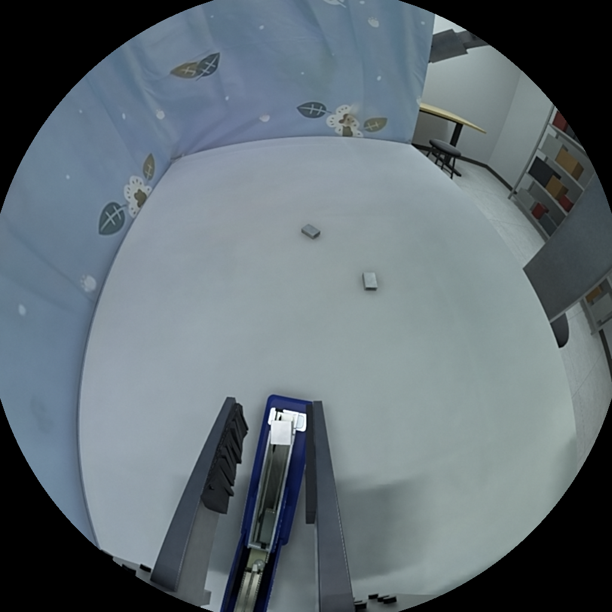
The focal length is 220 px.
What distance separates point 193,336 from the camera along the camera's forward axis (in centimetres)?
17.9

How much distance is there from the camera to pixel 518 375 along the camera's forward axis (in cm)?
15.2

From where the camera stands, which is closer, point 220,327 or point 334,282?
point 220,327

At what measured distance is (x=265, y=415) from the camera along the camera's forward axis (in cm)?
14.2

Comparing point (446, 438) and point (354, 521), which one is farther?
point (446, 438)

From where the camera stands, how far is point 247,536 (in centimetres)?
8.2

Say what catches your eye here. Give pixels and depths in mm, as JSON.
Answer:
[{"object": "grey staple strip", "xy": [277, 427], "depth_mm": 111}]

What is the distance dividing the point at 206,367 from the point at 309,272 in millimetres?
129

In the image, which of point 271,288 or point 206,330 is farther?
point 271,288

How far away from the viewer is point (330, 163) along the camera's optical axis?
33.9 centimetres

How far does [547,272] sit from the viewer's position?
0.273 m

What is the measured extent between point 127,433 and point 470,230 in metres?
0.493

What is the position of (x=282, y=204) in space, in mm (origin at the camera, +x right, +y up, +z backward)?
(-31, 134, -270)

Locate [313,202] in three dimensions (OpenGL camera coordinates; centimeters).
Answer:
(1.0, 13.7, -27.2)

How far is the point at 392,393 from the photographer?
0.156m

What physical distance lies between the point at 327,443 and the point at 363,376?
0.105 metres

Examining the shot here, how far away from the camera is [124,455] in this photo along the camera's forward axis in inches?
4.65

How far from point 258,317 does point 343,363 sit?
83mm
